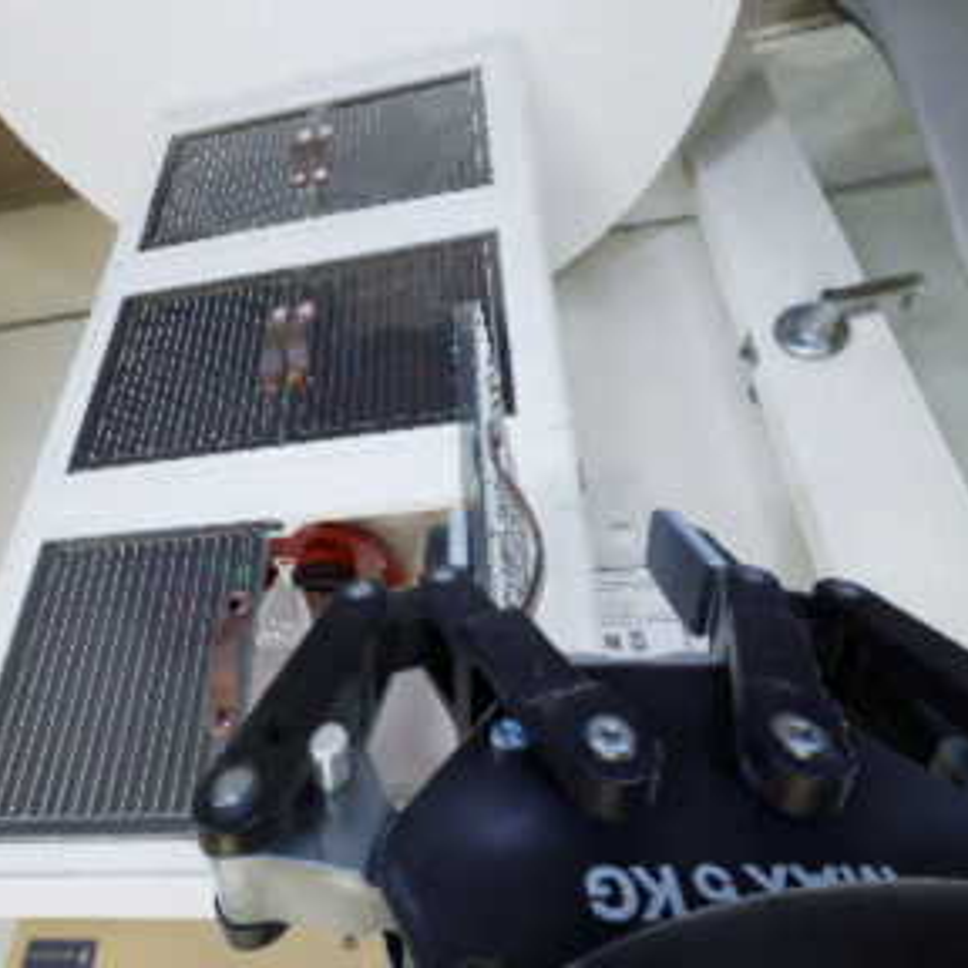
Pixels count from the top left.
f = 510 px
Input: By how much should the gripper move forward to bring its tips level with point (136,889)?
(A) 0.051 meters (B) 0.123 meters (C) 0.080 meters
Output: (A)
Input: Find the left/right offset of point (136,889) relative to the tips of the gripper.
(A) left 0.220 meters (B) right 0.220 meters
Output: (A)
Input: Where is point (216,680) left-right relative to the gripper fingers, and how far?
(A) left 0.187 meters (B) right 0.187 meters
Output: (A)
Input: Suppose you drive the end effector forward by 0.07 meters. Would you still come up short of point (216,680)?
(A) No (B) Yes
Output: (B)
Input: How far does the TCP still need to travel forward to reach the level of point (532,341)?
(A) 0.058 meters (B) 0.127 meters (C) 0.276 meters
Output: (C)
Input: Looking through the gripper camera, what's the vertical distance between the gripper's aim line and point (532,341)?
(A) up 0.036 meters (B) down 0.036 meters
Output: (A)
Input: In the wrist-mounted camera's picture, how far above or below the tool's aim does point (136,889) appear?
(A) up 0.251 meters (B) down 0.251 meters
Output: (B)
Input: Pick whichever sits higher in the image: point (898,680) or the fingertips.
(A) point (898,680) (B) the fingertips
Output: (B)
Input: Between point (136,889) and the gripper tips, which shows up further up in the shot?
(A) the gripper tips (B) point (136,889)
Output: (A)
